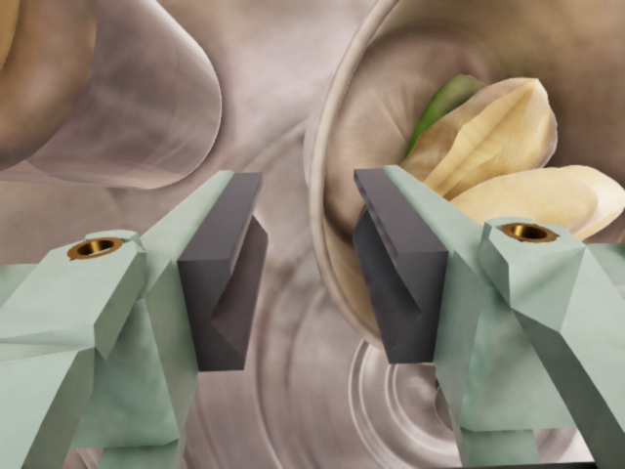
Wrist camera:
viewer distance to the point at (393, 319):
64 mm
the point at (562, 215) depth from viewpoint:
116 mm
depth at the point at (211, 367):
61 mm
the point at (265, 119) distance to camera:
258 mm
the point at (319, 2) vs the point at (378, 119) closest:
the point at (378, 119)
